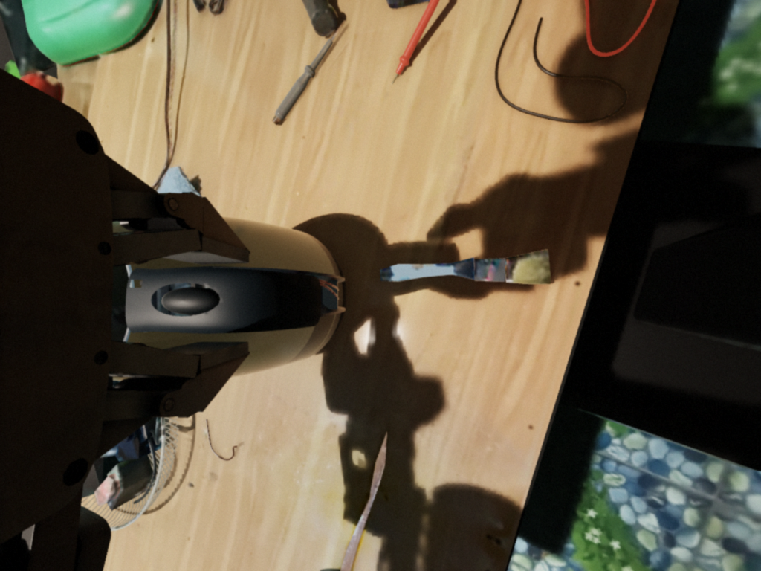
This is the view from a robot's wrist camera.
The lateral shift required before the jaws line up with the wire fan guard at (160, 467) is 23 centimetres to the left.
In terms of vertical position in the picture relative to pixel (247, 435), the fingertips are further up.
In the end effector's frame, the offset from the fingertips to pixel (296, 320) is 3 centimetres to the right, 1 centimetre down and 1 centimetre forward.
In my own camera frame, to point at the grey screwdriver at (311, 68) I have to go up.
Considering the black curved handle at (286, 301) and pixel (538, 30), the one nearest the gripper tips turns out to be the black curved handle at (286, 301).
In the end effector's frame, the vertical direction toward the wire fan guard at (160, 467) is down.
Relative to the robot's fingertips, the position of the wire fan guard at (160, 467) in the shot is lower.
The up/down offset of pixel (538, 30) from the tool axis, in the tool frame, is 24 centimetres up.
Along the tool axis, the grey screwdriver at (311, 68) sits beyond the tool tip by 18 centimetres.
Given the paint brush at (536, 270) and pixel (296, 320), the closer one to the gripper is pixel (296, 320).
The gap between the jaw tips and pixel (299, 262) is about 11 centimetres.
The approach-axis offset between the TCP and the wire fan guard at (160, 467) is 23 centimetres.
